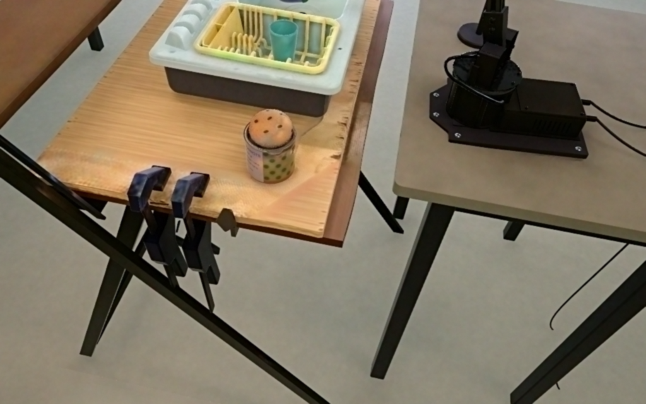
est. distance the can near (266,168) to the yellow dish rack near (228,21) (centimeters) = 25.0
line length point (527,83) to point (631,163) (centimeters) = 19.2
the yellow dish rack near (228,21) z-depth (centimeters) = 72.2
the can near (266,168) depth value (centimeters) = 62.0
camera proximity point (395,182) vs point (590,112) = point (395,182)
